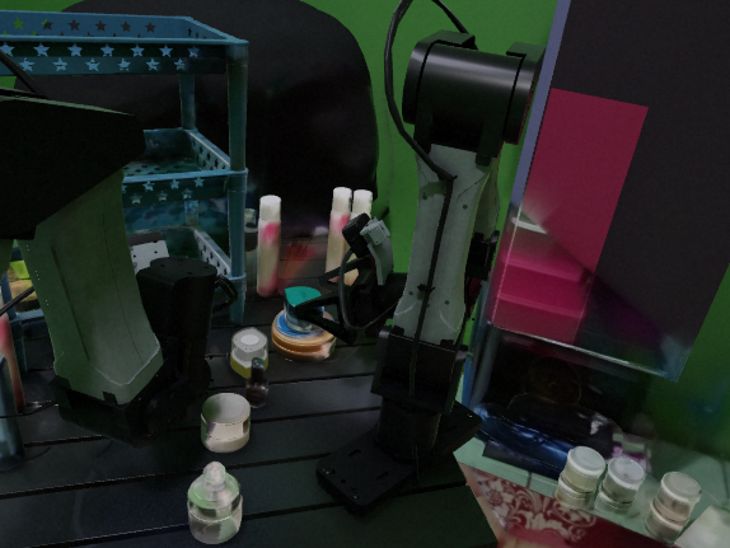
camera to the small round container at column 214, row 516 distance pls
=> 524 mm
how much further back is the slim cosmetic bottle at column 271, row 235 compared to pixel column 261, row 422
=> 185 mm
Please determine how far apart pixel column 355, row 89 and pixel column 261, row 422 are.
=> 666 mm
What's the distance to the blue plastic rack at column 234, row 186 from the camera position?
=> 742 mm
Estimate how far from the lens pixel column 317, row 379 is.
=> 771 mm
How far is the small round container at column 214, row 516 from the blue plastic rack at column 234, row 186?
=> 381 mm
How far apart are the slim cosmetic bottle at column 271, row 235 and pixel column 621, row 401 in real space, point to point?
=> 994 mm
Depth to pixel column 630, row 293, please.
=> 1144 mm
